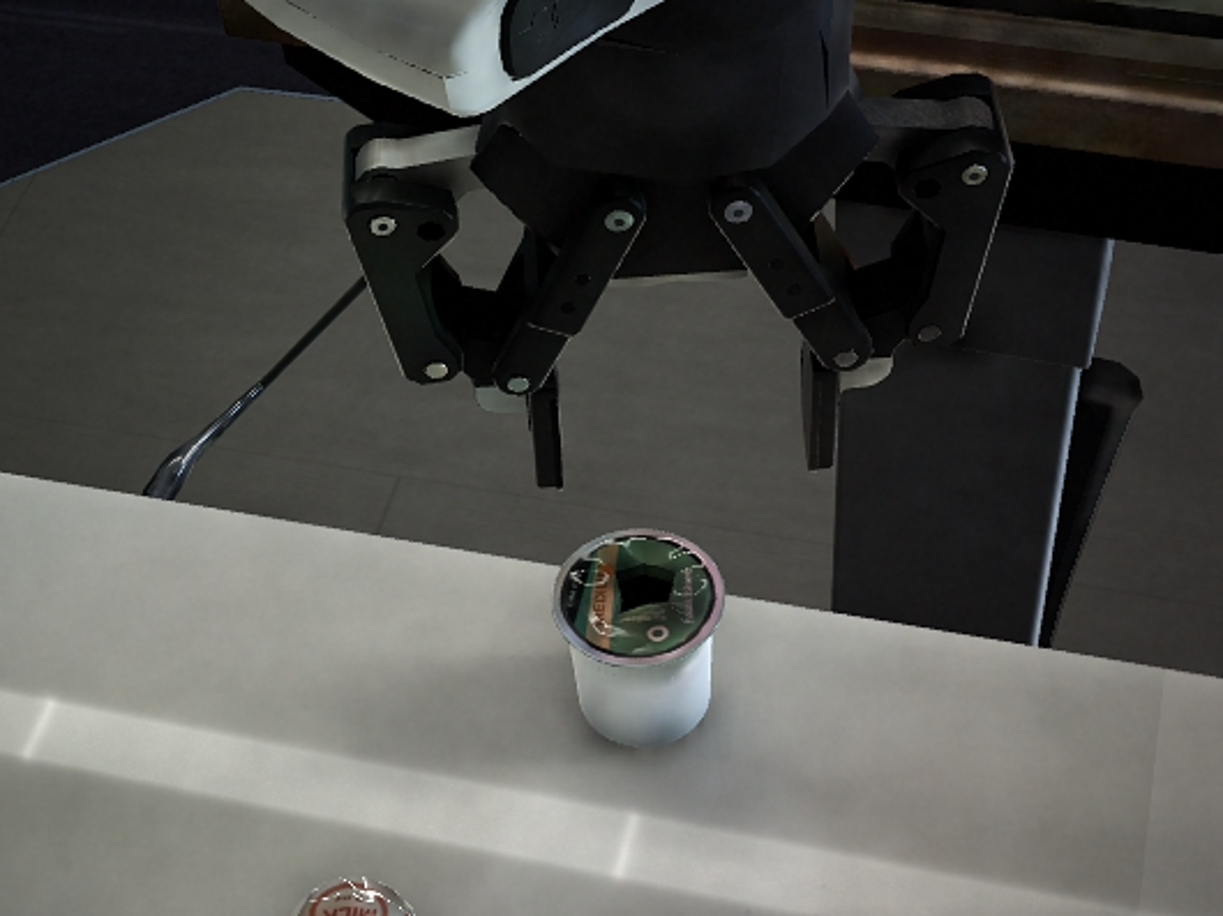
Compute the real length of the coffee pod at [617, 617].
(1) 26 millimeters
(2) 95 millimeters
(3) 61 millimeters
(4) 40 millimeters
3
How wide does the coffee pod at [617, 617] measure?
(1) 19 millimeters
(2) 38 millimeters
(3) 76 millimeters
(4) 152 millimeters
2
